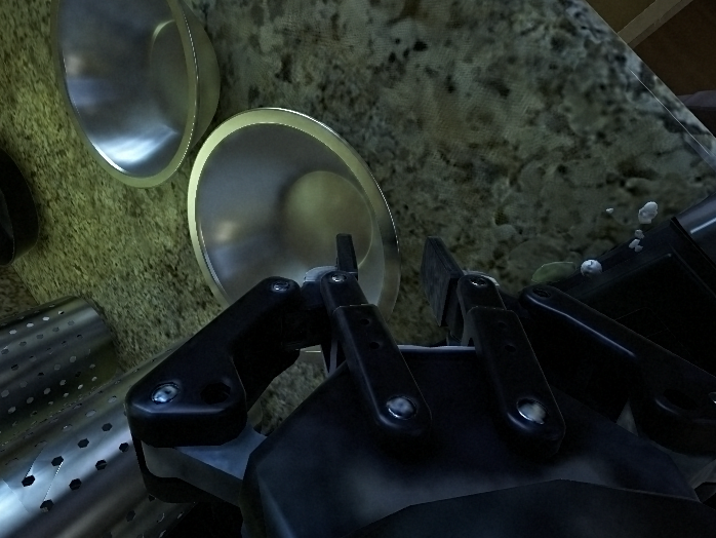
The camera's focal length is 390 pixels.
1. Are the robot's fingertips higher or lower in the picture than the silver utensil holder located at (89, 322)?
Higher.
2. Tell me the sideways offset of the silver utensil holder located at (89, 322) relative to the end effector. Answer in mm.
296 millimeters left.
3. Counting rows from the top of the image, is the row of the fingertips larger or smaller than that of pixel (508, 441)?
Smaller.
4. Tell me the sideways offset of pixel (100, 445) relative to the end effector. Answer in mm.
173 millimeters left.
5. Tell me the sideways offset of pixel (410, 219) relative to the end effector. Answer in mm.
20 millimeters right.
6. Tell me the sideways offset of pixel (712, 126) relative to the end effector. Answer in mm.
219 millimeters right.
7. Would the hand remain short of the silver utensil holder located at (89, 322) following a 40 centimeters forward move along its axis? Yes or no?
No
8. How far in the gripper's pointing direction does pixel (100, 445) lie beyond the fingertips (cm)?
Approximately 2.2 centimeters.
